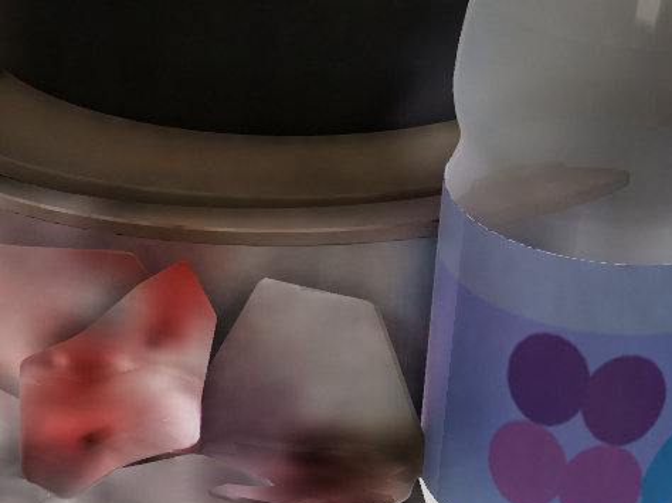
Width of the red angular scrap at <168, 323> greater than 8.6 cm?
No.
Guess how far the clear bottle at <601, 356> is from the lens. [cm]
34.6 cm.
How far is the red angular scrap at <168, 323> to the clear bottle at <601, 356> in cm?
8.1 cm.
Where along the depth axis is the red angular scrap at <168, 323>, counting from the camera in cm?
35.6 cm.
